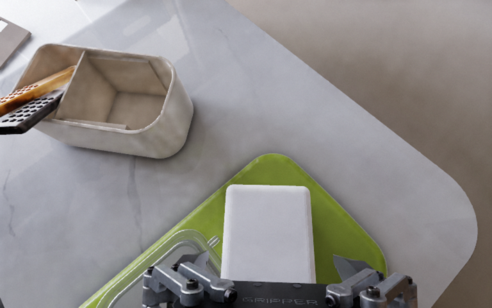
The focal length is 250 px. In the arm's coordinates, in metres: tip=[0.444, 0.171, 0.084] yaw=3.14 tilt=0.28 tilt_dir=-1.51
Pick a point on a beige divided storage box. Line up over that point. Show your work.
Beige divided storage box: pixel (150, 109)
Where the gripper would land: (268, 250)
Gap right in the picture ≈ -0.196 m
Gap up in the picture ≈ 0.219 m
Picture right, in the arm's axes = (cos(yaw), sin(yaw)) = (cos(3.14), sin(3.14)) = (-1.000, 0.002)
Picture up, in the arm's axes = (-sin(yaw), cos(yaw)) = (-0.002, -1.000)
Move = gap right × picture right + gap up × picture up = -0.196 × (-1.000, 0.002) + 0.219 × (-0.002, -1.000) = (0.196, -0.219) m
Goal = tip + move = (0.444, 0.171) + (0.196, -0.219) = (0.640, -0.048) m
Distance to move = √(0.196² + (-0.219)²) = 0.294 m
Lined up to begin with (within 0.02 m)? 0.294 ≥ 0.02, so no
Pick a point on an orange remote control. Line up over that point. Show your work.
Orange remote control: pixel (51, 82)
Where the gripper would land: (268, 250)
Gap right in the picture ≈ -0.300 m
Gap up in the picture ≈ 0.212 m
Picture right, in the arm's axes = (cos(yaw), sin(yaw)) = (cos(3.14), sin(3.14)) = (-1.000, 0.002)
Picture up, in the arm's axes = (-sin(yaw), cos(yaw)) = (-0.002, -1.000)
Move = gap right × picture right + gap up × picture up = -0.300 × (-1.000, 0.002) + 0.212 × (-0.002, -1.000) = (0.300, -0.213) m
Goal = tip + move = (0.444, 0.171) + (0.300, -0.213) = (0.744, -0.042) m
Distance to move = √(0.300² + (-0.213)²) = 0.368 m
Lined up to begin with (within 0.02 m)? 0.368 ≥ 0.02, so no
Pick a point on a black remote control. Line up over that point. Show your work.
Black remote control: pixel (31, 110)
Where the gripper would land: (268, 250)
Gap right in the picture ≈ -0.285 m
Gap up in the picture ≈ 0.152 m
Picture right, in the arm's axes = (cos(yaw), sin(yaw)) = (cos(3.14), sin(3.14)) = (-1.000, 0.002)
Picture up, in the arm's axes = (-sin(yaw), cos(yaw)) = (-0.002, -1.000)
Move = gap right × picture right + gap up × picture up = -0.285 × (-1.000, 0.002) + 0.152 × (-0.002, -1.000) = (0.285, -0.153) m
Goal = tip + move = (0.444, 0.171) + (0.285, -0.153) = (0.729, 0.018) m
Distance to move = √(0.285² + (-0.153)²) = 0.323 m
Lined up to begin with (within 0.02 m)? 0.323 ≥ 0.02, so no
